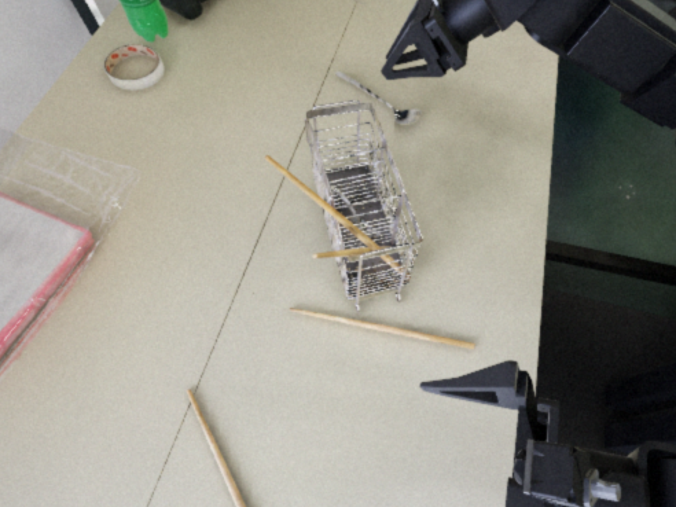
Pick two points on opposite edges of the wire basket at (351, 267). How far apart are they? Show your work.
Physical span ≈ 23.7 cm
Edge pixels: (339, 101), (391, 292)
Span in pixels = √((391 - 339)² + (292 - 101)²) = 198 px
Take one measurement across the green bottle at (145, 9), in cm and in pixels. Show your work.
Physical span ≈ 5.8 cm
Edge pixels: (128, 19), (159, 2)
Span in pixels = √((159 - 128)² + (19 - 2)²) = 35 px
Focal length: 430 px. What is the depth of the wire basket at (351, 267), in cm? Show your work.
Distance = focal length × physical span / span in pixels = 430 × 23.7 / 198 = 51.5 cm
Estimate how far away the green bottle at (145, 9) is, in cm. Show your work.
Distance = focal length × physical span / span in pixels = 430 × 5.8 / 35 = 71.3 cm
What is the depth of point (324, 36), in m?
0.785
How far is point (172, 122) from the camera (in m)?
0.672
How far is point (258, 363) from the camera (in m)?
0.525
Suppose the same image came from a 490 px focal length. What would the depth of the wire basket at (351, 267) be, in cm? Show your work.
Distance = focal length × physical span / span in pixels = 490 × 23.7 / 198 = 58.7 cm
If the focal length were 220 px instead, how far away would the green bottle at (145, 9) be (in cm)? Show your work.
Distance = focal length × physical span / span in pixels = 220 × 5.8 / 35 = 36.5 cm
